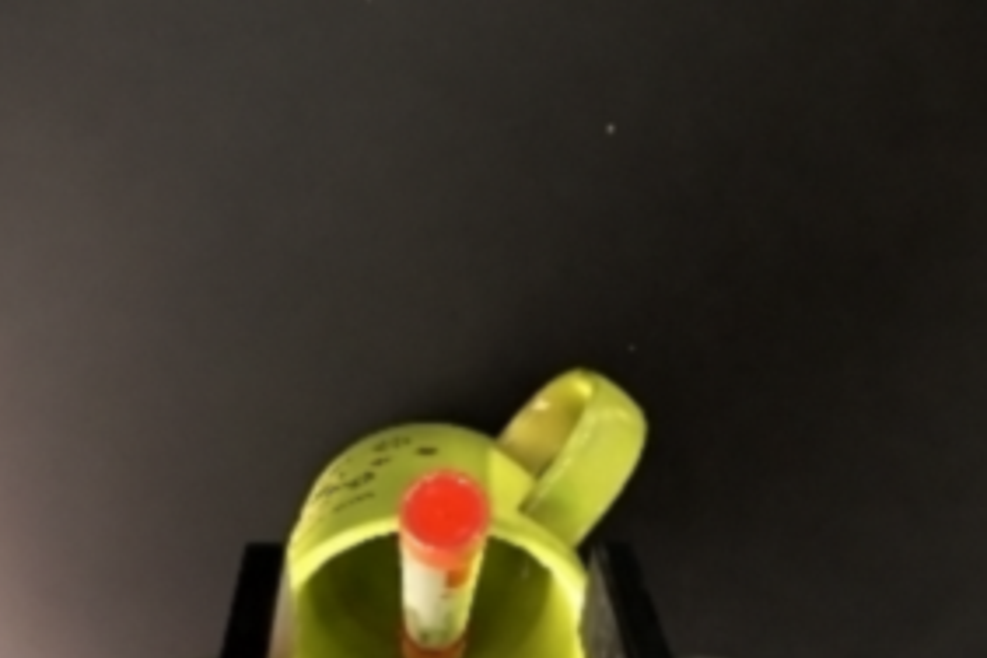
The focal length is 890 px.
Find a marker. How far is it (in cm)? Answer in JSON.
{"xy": [435, 624], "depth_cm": 20.1}
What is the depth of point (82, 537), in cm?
28.8
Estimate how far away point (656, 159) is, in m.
0.271
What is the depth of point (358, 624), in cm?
27.3
